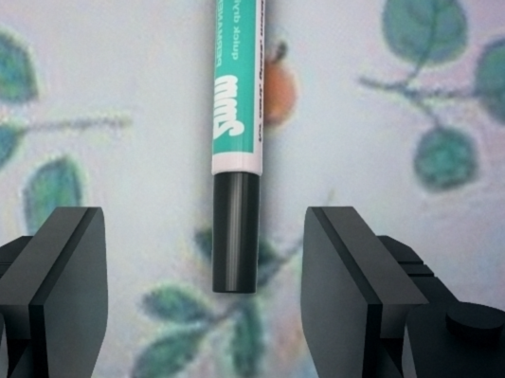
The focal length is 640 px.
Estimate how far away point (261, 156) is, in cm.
20.4
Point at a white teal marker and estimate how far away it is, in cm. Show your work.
Location: (239, 42)
Edge pixels: (214, 87), (263, 88)
Apparent span = sqrt((263 - 214)^2 + (88 - 87)^2) = 49 px
Real span: about 1.6 cm
Distance = focal length * real span / apparent span = 640 * 1.6 / 49 = 20.9 cm
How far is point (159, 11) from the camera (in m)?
0.223
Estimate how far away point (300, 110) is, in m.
0.218
